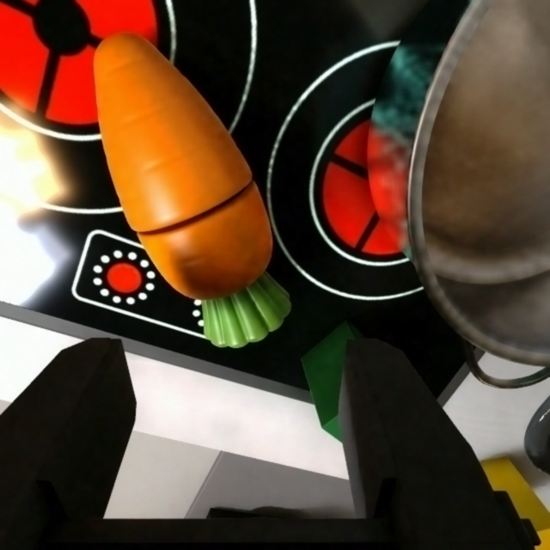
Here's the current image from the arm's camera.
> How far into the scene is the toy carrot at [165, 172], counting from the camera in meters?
about 0.098 m
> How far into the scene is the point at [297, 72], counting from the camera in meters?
about 0.126 m
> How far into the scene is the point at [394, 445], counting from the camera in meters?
about 0.067 m
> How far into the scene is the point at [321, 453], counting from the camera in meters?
about 0.205 m
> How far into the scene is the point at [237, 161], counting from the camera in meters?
about 0.109 m
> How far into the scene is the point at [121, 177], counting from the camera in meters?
about 0.102 m
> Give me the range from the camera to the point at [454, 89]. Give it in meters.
about 0.133 m
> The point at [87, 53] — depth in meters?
about 0.117 m
